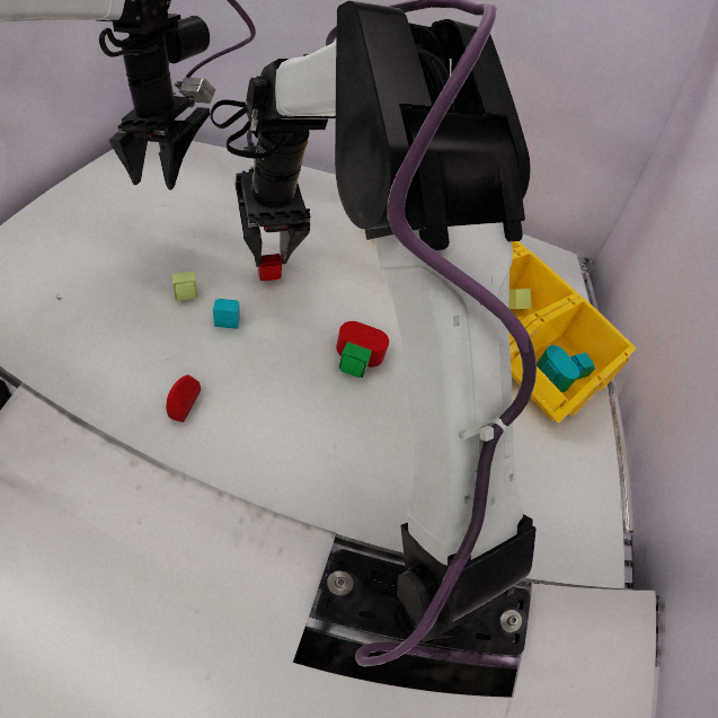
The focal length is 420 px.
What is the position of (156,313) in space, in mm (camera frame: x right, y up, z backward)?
(-273, 55, -523)

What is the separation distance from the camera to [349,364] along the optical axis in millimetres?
504

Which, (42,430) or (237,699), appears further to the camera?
(42,430)

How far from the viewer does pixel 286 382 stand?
498mm

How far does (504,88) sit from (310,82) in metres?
0.159

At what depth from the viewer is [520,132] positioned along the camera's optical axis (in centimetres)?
19.6

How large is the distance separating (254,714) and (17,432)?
1.236 feet

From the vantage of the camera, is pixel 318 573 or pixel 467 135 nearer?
pixel 467 135

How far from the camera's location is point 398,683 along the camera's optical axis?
33.7 cm

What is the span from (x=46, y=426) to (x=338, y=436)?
1.101 ft

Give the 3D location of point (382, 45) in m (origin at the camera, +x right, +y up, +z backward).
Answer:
(0.011, 0.147, -0.161)

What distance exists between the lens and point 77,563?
0.309 m

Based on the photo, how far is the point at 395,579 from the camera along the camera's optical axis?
13.99 inches

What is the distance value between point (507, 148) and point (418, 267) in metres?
0.083

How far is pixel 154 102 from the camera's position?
1.367ft

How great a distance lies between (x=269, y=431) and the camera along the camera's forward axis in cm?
45.3

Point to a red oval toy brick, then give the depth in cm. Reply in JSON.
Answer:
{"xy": [374, 337], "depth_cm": 52.5}

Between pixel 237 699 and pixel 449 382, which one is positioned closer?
pixel 449 382
